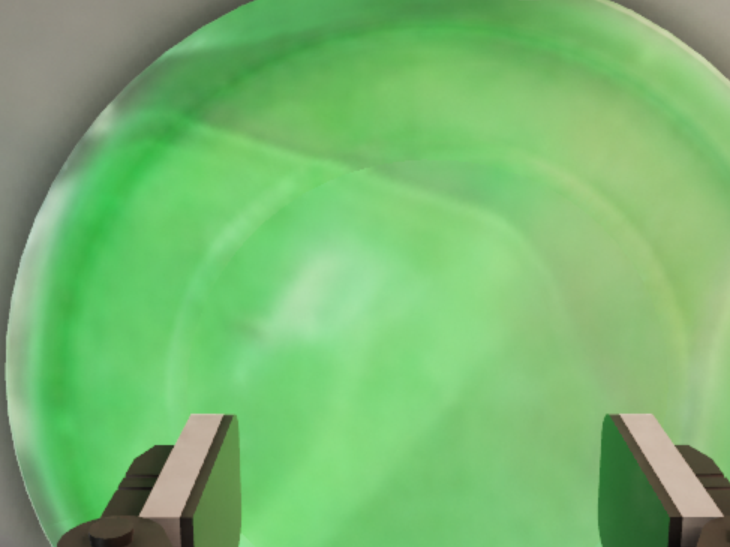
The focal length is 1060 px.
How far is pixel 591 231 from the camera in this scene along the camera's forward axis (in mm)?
238

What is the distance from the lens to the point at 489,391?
0.811 feet

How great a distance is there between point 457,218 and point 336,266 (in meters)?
0.03

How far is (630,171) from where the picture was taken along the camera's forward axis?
9.28 inches

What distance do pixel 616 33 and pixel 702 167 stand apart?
0.04 meters

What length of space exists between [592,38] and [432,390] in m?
0.09

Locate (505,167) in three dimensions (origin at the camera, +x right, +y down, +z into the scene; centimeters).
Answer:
(3.1, -2.4, 23.4)

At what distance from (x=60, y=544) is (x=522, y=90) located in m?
0.15

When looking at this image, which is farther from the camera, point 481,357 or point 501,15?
point 481,357

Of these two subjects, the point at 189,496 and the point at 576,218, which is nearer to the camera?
the point at 189,496

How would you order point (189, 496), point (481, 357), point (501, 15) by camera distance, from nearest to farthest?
point (189, 496) < point (501, 15) < point (481, 357)

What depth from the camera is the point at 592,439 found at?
250 mm

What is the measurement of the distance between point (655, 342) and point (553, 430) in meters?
0.03

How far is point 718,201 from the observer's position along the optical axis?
237mm

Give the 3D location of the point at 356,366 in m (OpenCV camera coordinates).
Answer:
(-0.002, 0.022, 0.246)

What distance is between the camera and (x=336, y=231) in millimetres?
238

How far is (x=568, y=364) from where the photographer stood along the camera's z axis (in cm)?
24.6

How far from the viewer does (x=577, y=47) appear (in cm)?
22.7

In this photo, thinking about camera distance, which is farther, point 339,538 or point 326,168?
point 339,538

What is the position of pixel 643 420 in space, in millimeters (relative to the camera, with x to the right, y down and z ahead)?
(42, 22, 157)

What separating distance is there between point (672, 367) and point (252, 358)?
9.8 cm

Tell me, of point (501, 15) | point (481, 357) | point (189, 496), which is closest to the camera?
point (189, 496)

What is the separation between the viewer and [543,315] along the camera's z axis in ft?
0.80
